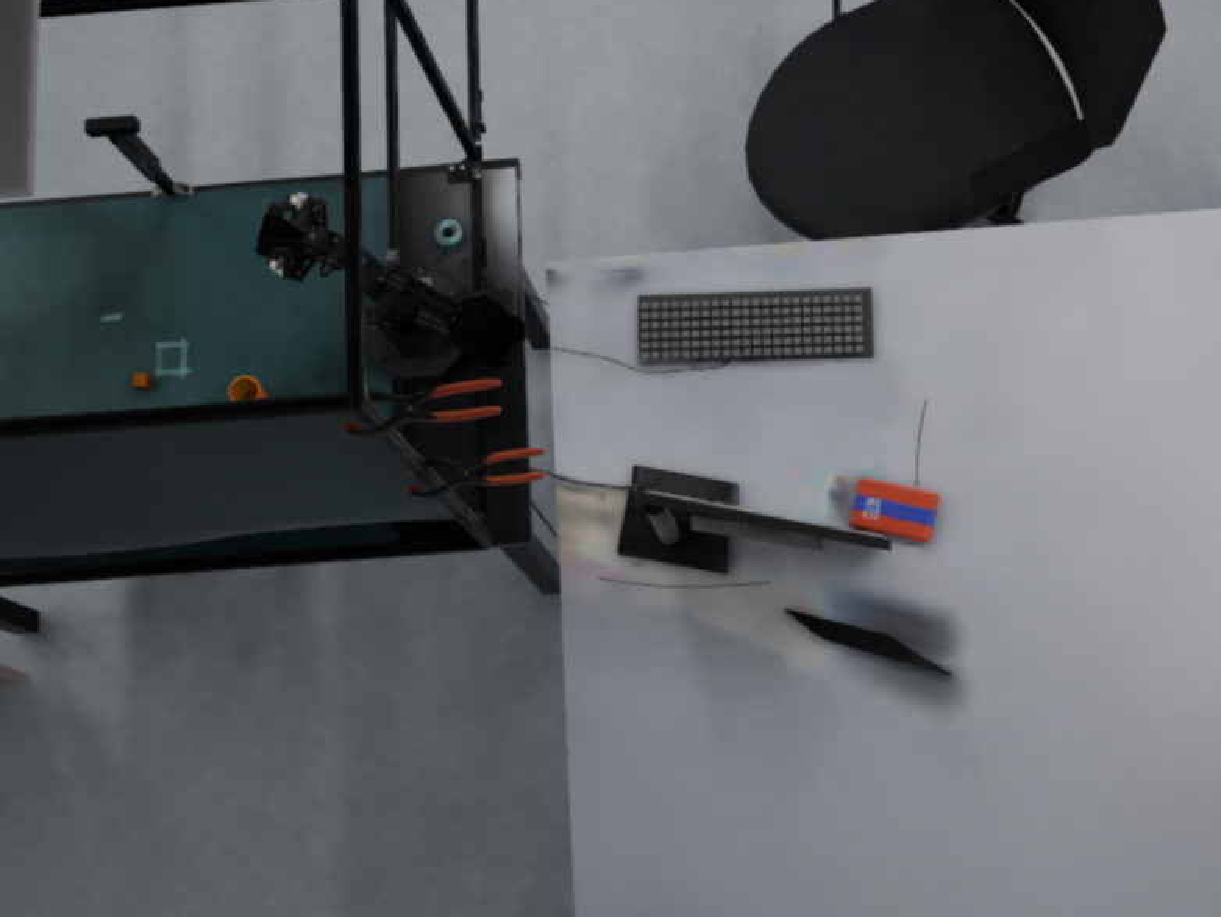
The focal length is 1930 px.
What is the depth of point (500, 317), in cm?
325.7
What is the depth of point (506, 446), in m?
3.575
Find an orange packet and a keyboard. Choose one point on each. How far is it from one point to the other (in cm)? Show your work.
Orange packet: at (909, 514), depth ≈ 350.3 cm
Keyboard: at (737, 335), depth ≈ 360.8 cm
Difference across the image ≈ 45.5 cm
Depth difference = 360.8 − 350.3 = 10.5 cm
Straight-line distance = √(difference across the image² + depth difference²) = √(45.5² + 10.5²) = 46.7 cm
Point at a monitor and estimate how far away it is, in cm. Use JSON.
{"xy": [706, 524], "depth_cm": 323.6}
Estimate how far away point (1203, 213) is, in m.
3.650
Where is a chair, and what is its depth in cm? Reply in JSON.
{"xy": [992, 122], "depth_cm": 397.9}
